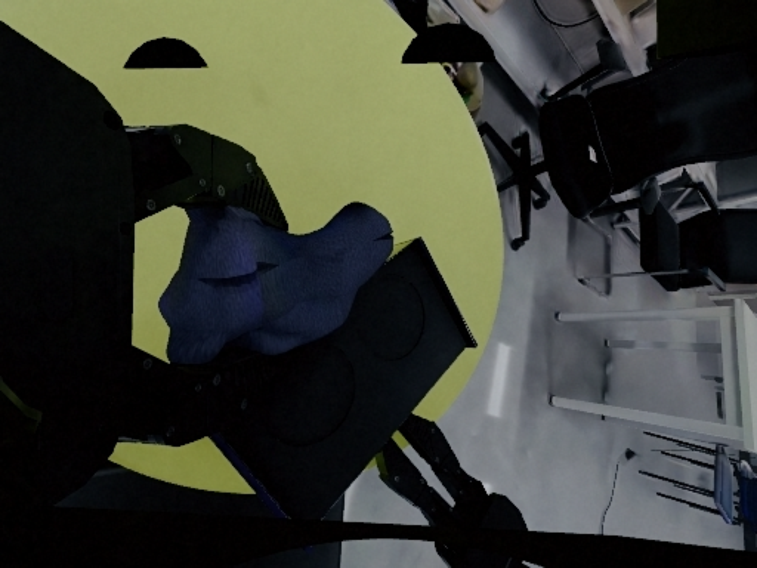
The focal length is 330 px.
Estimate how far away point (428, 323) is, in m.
0.342
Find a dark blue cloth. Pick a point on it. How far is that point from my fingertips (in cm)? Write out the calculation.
Where the fingertips would meet: at (270, 285), depth ≈ 20.8 cm
Dark blue cloth: at (287, 286), depth ≈ 17.3 cm
Ahead = object depth − fingertip depth = 17.3 − 20.8 = -3.5 cm
Right of the fingertips ≈ 2.0 cm
Down from the fingertips ≈ 0.0 cm
Total distance = √(ahead² + right² + down²) = √((-3.5)² + 2.0² + 0.0²) = 4.0 cm
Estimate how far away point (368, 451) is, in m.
0.290
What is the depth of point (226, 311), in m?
0.144
